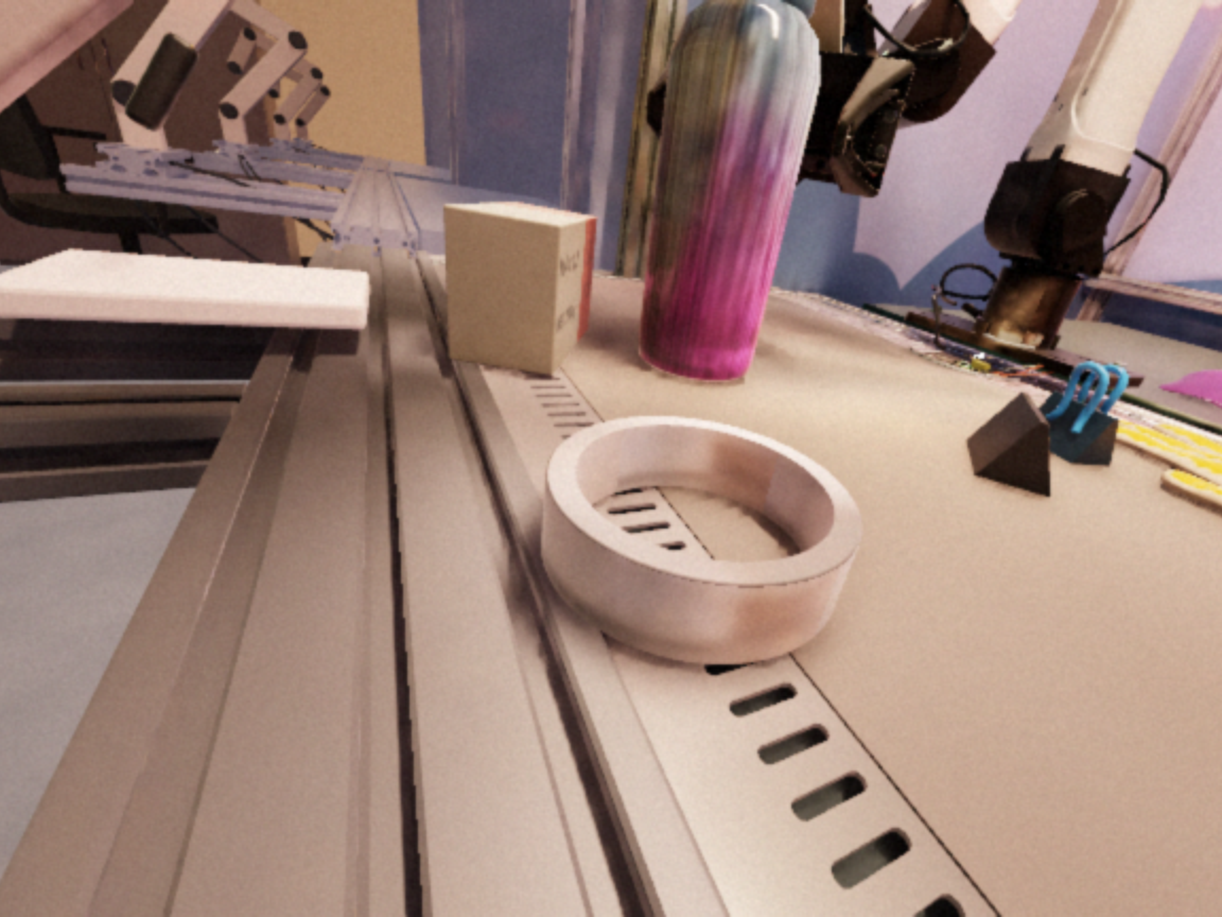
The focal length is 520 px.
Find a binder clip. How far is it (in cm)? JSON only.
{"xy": [1074, 419], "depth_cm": 28.5}
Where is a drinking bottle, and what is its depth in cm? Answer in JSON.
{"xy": [709, 166], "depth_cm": 24.7}
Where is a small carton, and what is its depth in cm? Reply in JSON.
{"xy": [539, 262], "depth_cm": 24.1}
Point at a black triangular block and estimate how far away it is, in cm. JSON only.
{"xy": [1006, 442], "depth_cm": 23.8}
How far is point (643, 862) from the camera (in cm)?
8.3
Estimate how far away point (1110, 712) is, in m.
0.128
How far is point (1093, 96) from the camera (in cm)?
38.3
